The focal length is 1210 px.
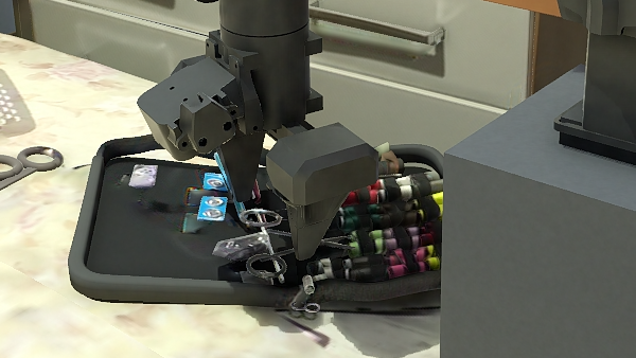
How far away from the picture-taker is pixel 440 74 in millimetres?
1651

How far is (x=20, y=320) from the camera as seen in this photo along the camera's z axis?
0.788 metres

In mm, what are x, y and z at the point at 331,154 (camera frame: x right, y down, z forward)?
(8, -15, 732)

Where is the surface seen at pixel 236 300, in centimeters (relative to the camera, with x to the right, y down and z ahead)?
(-5.4, 8.1, 81.1)

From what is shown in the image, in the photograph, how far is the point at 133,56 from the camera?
199.6 cm

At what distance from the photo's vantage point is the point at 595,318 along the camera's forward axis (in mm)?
572

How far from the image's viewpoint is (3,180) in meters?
0.951

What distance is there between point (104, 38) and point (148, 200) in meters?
1.159

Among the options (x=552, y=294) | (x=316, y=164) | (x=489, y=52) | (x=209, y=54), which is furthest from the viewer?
(x=489, y=52)

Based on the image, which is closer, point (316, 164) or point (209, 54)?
point (316, 164)

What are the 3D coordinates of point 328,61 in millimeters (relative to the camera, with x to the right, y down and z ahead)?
(15, -171, 1766)

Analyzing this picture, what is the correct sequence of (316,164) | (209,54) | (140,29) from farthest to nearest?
(140,29) → (209,54) → (316,164)

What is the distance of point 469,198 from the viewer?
59.4 centimetres

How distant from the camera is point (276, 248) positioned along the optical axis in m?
0.869

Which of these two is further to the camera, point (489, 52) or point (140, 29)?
point (140, 29)

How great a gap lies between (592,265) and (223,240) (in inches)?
14.14

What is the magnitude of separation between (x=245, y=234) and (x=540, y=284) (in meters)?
0.340

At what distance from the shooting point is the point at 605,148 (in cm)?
58.1

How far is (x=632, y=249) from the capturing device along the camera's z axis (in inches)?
21.42

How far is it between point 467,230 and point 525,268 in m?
0.035

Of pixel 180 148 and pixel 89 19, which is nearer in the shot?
pixel 180 148

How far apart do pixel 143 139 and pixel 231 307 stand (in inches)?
7.73

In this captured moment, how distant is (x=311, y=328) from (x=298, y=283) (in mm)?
45
